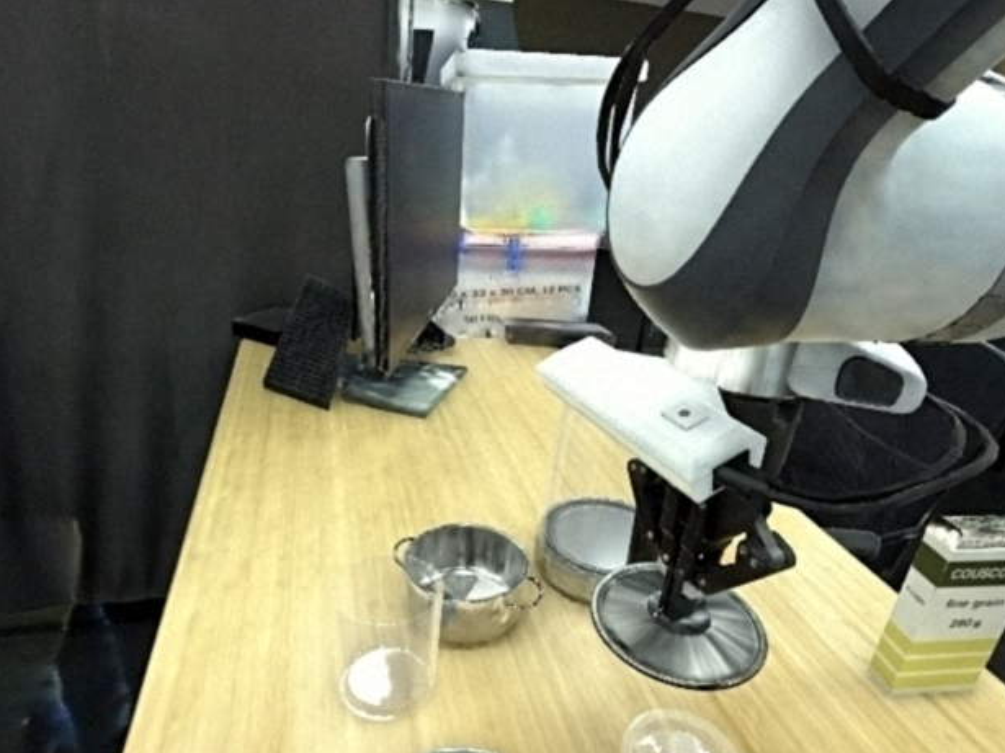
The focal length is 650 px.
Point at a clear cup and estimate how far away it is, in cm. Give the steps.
Pixel: (371, 637)
Edges: (386, 553), (386, 721)
Apparent span = 721 - 553 = 168 px
Physical span: about 12.9 cm
Distance = focal length * physical span / apparent span = 650 * 12.9 / 168 = 49.9 cm
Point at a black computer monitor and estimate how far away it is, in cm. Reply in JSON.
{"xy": [391, 257], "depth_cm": 81.6}
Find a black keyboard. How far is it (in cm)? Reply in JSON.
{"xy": [311, 335], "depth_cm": 114.6}
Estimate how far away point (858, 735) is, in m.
0.54
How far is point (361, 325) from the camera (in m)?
1.08
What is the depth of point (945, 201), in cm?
19.4
